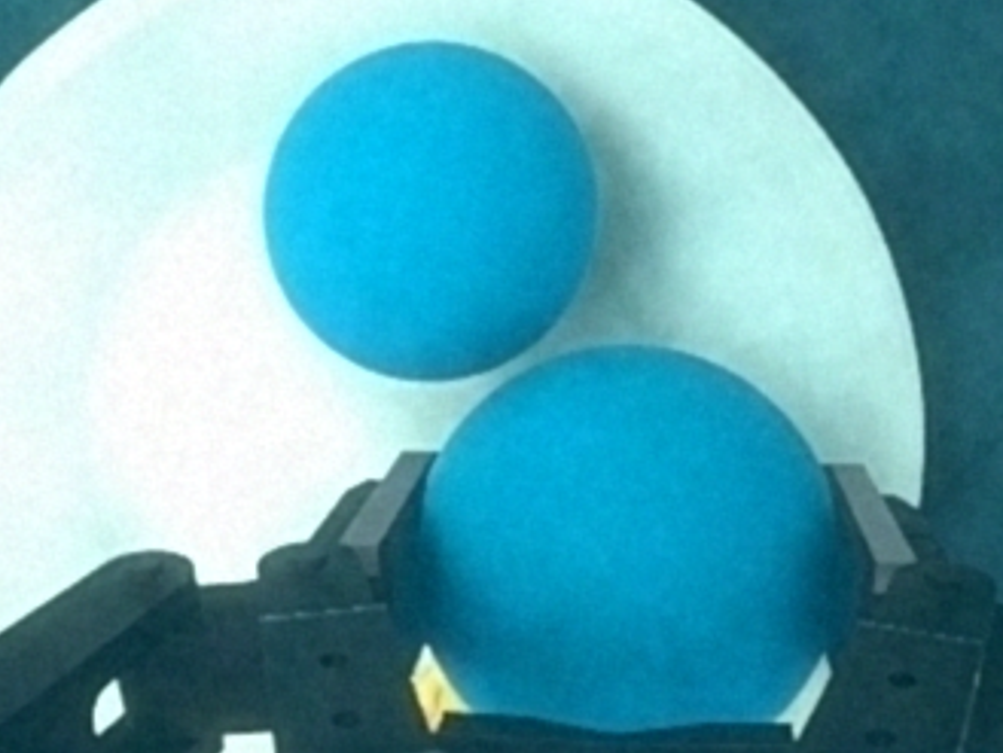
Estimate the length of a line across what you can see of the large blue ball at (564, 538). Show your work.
Actual span ≈ 5.4 cm
Endpoints: (418, 538), (834, 538)
Apparent span = 834 - 418 = 416 px
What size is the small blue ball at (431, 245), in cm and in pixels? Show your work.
Actual span ≈ 4.7 cm
Endpoints: (431, 39), (431, 380)
Apparent span = 380 - 39 = 341 px
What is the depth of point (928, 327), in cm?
18.0
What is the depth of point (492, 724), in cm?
8.4
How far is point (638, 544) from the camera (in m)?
0.115
